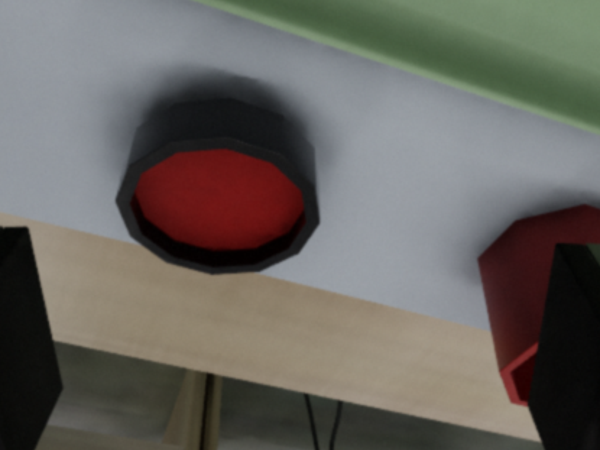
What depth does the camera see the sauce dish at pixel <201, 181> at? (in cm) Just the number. 18.8
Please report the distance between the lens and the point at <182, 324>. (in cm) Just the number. 30.4
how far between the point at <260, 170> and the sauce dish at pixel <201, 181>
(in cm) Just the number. 1.6
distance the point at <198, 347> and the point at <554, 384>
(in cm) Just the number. 23.6
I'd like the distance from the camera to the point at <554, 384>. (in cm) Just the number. 9.5
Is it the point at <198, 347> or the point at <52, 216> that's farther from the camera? point at <198, 347>
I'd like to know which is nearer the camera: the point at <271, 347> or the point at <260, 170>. point at <260, 170>
